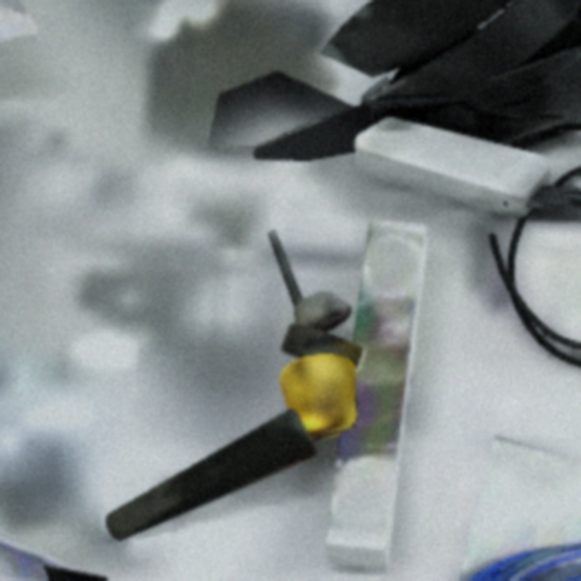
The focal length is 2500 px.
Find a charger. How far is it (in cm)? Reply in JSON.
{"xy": [389, 142], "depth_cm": 123.3}
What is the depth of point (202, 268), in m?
1.23
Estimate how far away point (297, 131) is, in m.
1.26
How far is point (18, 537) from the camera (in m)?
1.17
